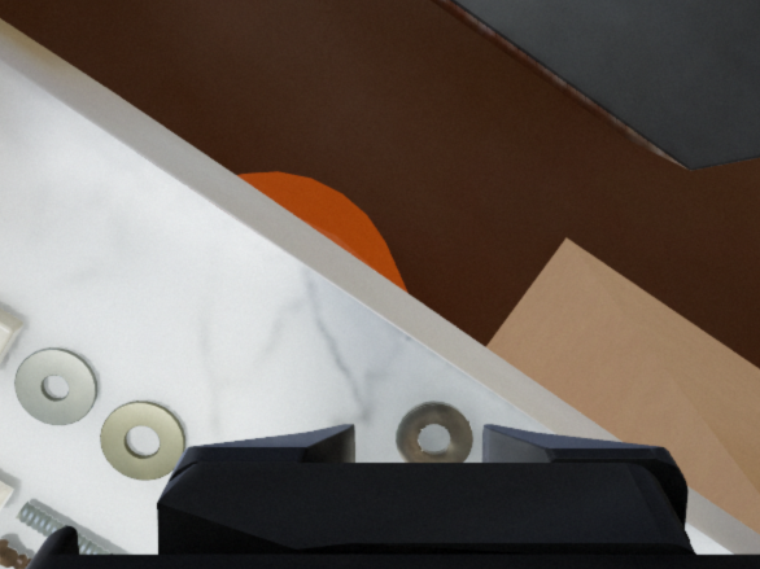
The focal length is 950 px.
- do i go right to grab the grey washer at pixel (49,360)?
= No
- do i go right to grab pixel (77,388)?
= No
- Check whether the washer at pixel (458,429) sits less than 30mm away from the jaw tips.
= Yes
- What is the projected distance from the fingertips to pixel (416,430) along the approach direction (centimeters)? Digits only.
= 0.6
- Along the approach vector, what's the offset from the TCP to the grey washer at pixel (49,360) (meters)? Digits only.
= 0.007
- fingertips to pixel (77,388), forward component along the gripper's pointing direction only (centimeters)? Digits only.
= 0.7
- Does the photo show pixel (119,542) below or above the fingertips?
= Below
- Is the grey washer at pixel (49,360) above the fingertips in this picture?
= Yes
